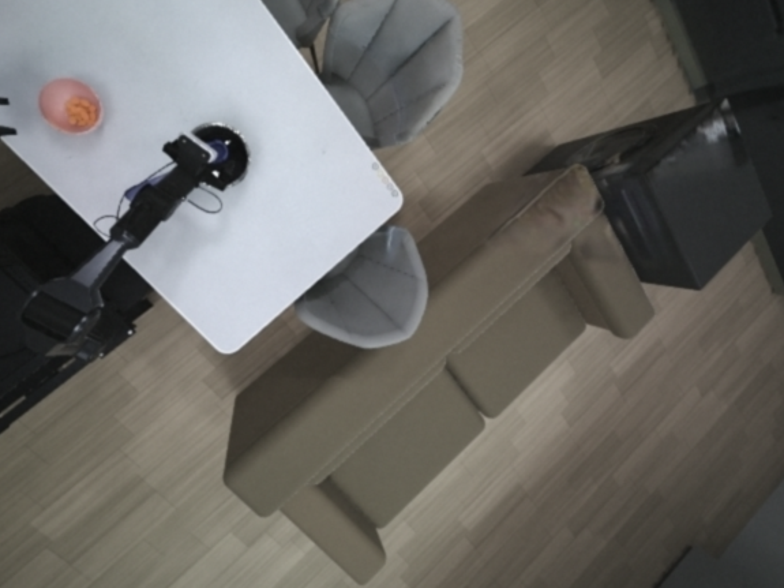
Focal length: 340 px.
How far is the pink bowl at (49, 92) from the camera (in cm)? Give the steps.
Physical size ≈ 12.9 cm
Opposite edges: (70, 78), (70, 133)
Size in pixels = 133 − 78 = 55 px
Distance from the camera = focal length × physical size ÷ size in pixels = 340 × 12.9 ÷ 55 = 79.7 cm
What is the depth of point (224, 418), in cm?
179.9
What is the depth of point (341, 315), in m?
1.121
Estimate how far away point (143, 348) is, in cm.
167.1
